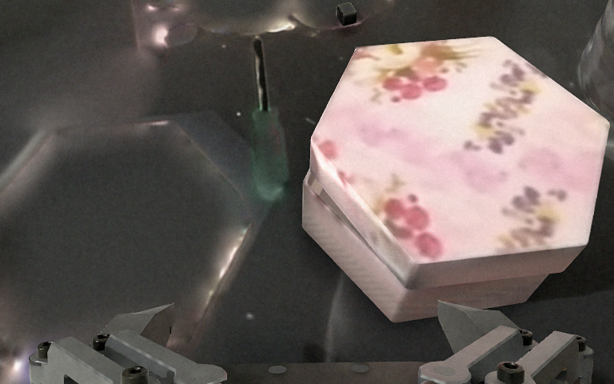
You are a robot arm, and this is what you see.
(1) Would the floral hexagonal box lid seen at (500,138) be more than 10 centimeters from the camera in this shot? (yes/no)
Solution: yes
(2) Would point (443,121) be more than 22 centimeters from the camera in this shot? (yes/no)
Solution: yes
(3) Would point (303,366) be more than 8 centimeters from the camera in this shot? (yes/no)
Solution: yes
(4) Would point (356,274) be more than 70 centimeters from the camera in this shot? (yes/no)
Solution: no
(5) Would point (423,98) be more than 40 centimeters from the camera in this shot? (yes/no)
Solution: no
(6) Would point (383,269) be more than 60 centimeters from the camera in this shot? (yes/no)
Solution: no
